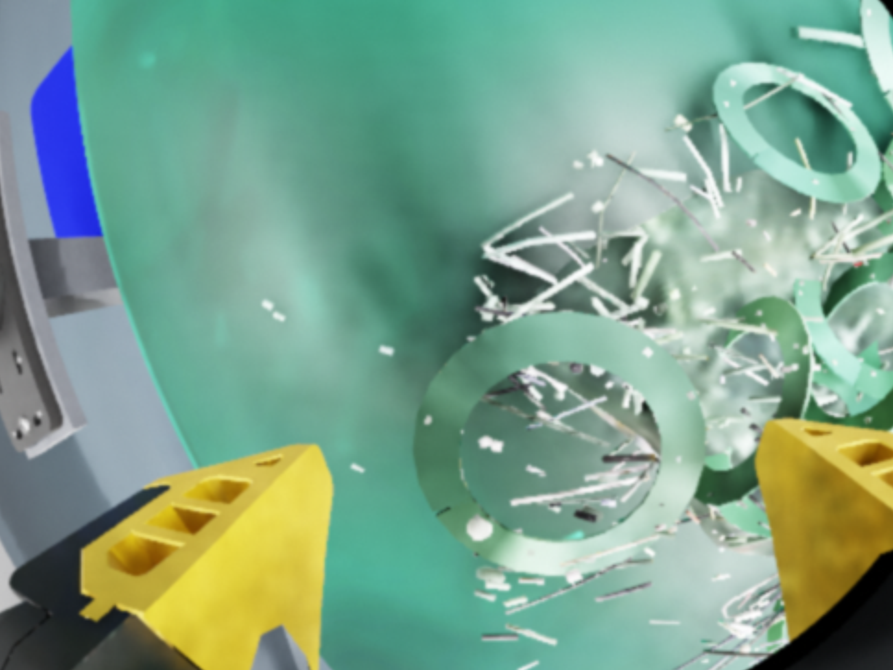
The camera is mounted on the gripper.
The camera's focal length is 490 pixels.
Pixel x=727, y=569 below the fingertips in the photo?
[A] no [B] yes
B
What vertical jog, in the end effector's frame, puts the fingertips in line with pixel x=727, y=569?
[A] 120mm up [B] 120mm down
B
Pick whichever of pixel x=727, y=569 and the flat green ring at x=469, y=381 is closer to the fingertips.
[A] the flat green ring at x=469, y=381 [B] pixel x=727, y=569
A
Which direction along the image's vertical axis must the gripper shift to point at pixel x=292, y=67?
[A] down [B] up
B
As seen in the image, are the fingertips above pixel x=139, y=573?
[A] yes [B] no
A
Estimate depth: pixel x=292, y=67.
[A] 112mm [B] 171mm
B
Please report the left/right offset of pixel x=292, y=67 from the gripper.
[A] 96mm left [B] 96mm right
A
